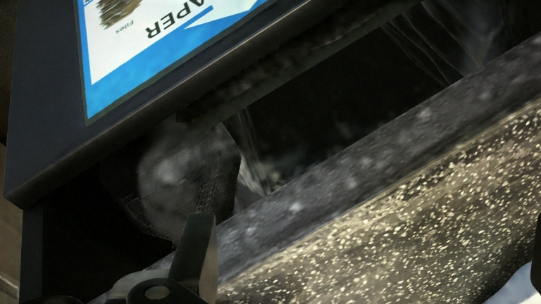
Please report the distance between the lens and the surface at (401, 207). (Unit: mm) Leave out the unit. 266
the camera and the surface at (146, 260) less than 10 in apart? No
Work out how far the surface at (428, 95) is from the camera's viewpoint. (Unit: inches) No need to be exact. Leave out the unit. 32
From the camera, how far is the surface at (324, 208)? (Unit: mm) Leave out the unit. 266
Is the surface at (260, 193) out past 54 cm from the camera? Yes
